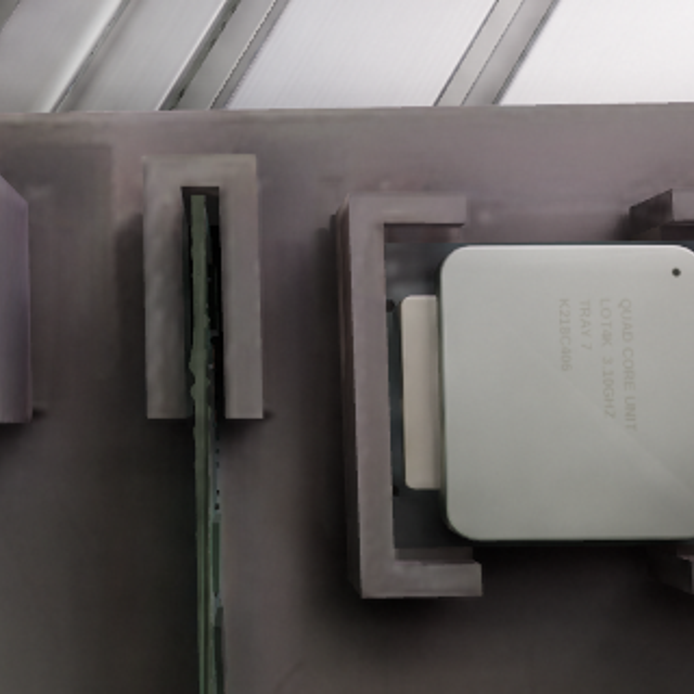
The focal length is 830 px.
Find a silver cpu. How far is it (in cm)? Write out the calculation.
Position in the image: (580, 335)
Edges: (566, 241), (570, 546)
Apparent size = sqrt((570 - 566)**2 + (546 - 241)**2) = 305 px
True size ~ 4.3 cm
Distance = focal length * true size / apparent size = 830 * 4.3 / 305 = 11.7 cm
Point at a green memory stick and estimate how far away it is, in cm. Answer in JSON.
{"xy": [207, 480], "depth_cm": 10.3}
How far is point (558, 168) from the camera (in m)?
0.136
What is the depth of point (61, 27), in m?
0.145
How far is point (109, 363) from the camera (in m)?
0.133
